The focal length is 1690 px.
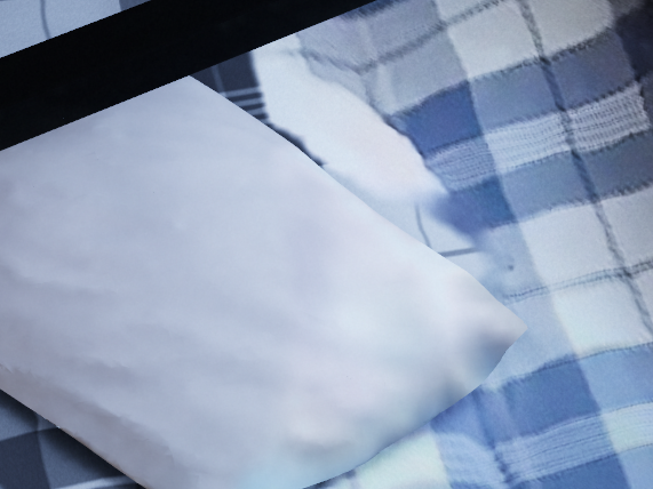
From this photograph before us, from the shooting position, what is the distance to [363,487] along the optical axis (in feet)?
4.74

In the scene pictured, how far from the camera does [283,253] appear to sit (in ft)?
4.80

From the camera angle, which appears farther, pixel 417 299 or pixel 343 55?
pixel 343 55

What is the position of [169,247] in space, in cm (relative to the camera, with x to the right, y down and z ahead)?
(-13.5, 0.2, 145.4)

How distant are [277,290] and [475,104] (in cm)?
34.0

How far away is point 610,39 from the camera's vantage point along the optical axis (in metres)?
1.71

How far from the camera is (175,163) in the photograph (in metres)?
1.50

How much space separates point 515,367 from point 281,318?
0.23 meters

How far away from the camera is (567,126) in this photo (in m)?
1.66

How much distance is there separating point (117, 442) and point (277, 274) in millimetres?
198

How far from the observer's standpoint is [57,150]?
4.983 ft

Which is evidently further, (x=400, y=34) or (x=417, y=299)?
(x=400, y=34)

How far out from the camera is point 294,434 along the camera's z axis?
1417 millimetres

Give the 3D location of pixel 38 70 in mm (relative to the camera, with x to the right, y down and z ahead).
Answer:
(-143, -87, 836)

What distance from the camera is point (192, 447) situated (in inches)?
55.27

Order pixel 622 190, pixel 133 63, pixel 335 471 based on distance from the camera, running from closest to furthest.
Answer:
pixel 133 63 → pixel 335 471 → pixel 622 190

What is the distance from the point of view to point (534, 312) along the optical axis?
155.4 centimetres

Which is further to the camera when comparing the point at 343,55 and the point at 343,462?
the point at 343,55

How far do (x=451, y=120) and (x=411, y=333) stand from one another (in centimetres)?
28.1

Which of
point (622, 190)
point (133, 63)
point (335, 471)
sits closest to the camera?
point (133, 63)

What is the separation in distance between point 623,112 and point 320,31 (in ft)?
1.01

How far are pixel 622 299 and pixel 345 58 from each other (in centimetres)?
36.2

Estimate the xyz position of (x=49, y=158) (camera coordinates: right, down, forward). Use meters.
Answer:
(-0.249, -0.078, 1.513)
